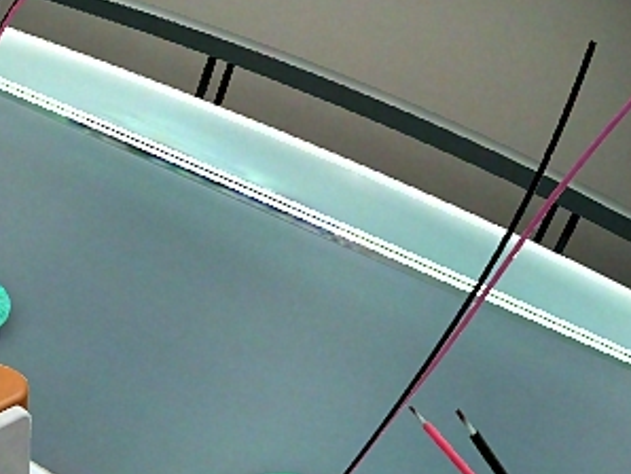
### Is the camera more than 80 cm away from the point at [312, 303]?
No.

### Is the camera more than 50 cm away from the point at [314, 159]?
Yes.

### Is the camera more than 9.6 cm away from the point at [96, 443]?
Yes.

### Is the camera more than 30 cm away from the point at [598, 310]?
Yes.

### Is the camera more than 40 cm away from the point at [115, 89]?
Yes.

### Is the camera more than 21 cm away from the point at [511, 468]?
Yes.

